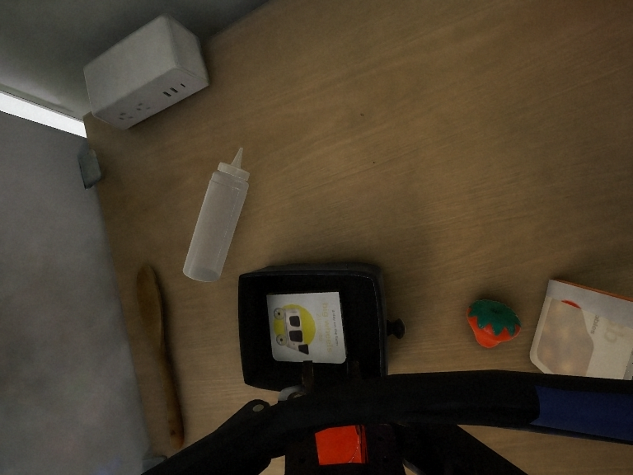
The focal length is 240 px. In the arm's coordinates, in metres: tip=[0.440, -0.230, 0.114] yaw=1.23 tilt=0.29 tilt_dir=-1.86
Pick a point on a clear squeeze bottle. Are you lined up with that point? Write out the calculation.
Clear squeeze bottle: at (213, 259)
Going straight down, the gripper lands at: (356, 311)
Gap right in the picture ≈ -0.191 m
Gap up in the picture ≈ 0.064 m
Picture right, in the arm's axes = (cos(yaw), sin(yaw)) = (cos(1.23), sin(1.23)) = (0.334, 0.942)
Picture up, in the arm's axes = (-sin(yaw), cos(yaw)) = (-0.942, 0.334)
Move = gap right * picture right + gap up * picture up = -0.191 * (0.334, 0.942) + 0.064 * (-0.942, 0.334) = (-0.124, -0.159) m
New position = tip + move = (0.440, -0.230) + (-0.124, -0.159) = (0.316, -0.389) m
Length of the move = sqrt((-0.124)^2 + (-0.159)^2) = 0.202 m
Lined up (within 0.02 m)? 0.202 >= 0.02, so no
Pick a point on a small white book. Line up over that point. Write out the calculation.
Small white book: at (290, 327)
Going straight down, the gripper lands at: (356, 311)
Gap right in the picture ≈ -0.086 m
Gap up in the picture ≈ -0.025 m
Picture right, in the arm's axes = (cos(yaw), sin(yaw)) = (cos(1.23), sin(1.23)) = (0.334, 0.942)
Picture up, in the arm's axes = (-sin(yaw), cos(yaw)) = (-0.942, 0.334)
Move = gap right * picture right + gap up * picture up = -0.086 * (0.334, 0.942) + (-0.025) * (-0.942, 0.334) = (-0.005, -0.089) m
New position = tip + move = (0.440, -0.230) + (-0.005, -0.089) = (0.435, -0.319) m
Length of the move = sqrt((-0.005)^2 + (-0.089)^2) = 0.089 m
Lined up before the move (within 0.02 m)? 0.089 >= 0.02, so no
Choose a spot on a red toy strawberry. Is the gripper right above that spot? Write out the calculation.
Red toy strawberry: at (495, 315)
Going straight down, the gripper lands at: (356, 311)
Gap right in the picture ≈ 0.141 m
Gap up in the picture ≈ 0.016 m
Picture right, in the arm's axes = (cos(yaw), sin(yaw)) = (cos(1.23), sin(1.23)) = (0.334, 0.942)
Picture up, in the arm's axes = (-sin(yaw), cos(yaw)) = (-0.942, 0.334)
Move = gap right * picture right + gap up * picture up = 0.141 * (0.334, 0.942) + 0.016 * (-0.942, 0.334) = (0.032, 0.138) m
New position = tip + move = (0.440, -0.230) + (0.032, 0.138) = (0.472, -0.092) m
Length of the move = sqrt(0.032^2 + 0.138^2) = 0.142 m
Lined up (within 0.02 m)? 0.142 >= 0.02, so no
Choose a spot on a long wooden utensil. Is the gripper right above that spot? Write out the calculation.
Long wooden utensil: at (147, 317)
Going straight down, the gripper lands at: (356, 311)
Gap right in the picture ≈ -0.346 m
Gap up in the picture ≈ -0.039 m
Picture right, in the arm's axes = (cos(yaw), sin(yaw)) = (cos(1.23), sin(1.23)) = (0.334, 0.942)
Picture up, in the arm's axes = (-sin(yaw), cos(yaw)) = (-0.942, 0.334)
Move = gap right * picture right + gap up * picture up = -0.346 * (0.334, 0.942) + (-0.039) * (-0.942, 0.334) = (-0.079, -0.339) m
New position = tip + move = (0.440, -0.230) + (-0.079, -0.339) = (0.361, -0.569) m
Length of the move = sqrt((-0.079)^2 + (-0.339)^2) = 0.348 m
Lined up (within 0.02 m)? 0.348 >= 0.02, so no
